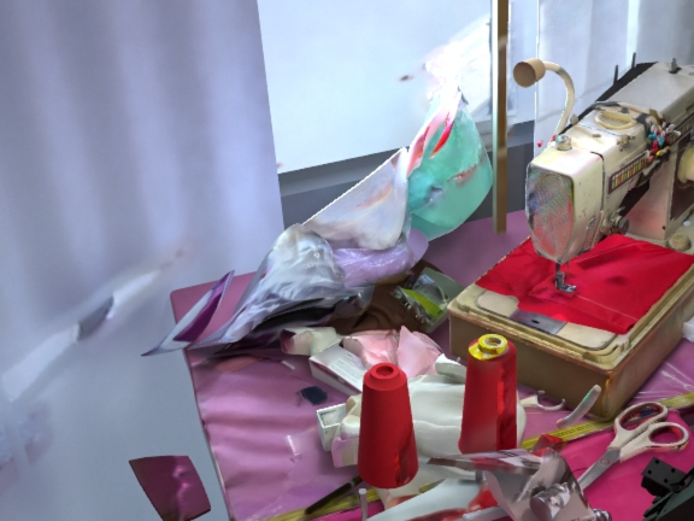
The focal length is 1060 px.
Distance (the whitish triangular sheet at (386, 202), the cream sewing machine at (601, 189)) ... 1 ft
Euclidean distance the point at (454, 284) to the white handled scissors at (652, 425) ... 1 ft
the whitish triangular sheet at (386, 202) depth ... 5 ft
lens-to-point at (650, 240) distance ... 5 ft
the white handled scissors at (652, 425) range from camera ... 4 ft
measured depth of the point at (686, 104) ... 4 ft
